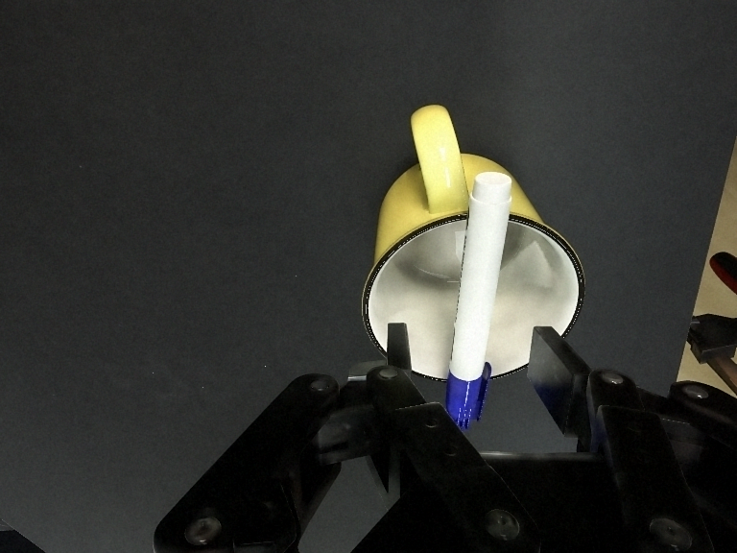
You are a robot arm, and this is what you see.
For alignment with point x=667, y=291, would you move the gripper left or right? right
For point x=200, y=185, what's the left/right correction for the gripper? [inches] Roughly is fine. left 5
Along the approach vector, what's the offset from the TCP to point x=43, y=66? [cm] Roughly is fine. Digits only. 9
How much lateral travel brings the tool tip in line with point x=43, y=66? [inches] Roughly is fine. left 8
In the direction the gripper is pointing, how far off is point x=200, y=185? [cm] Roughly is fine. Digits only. 11
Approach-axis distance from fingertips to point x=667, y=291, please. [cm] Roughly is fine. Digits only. 13
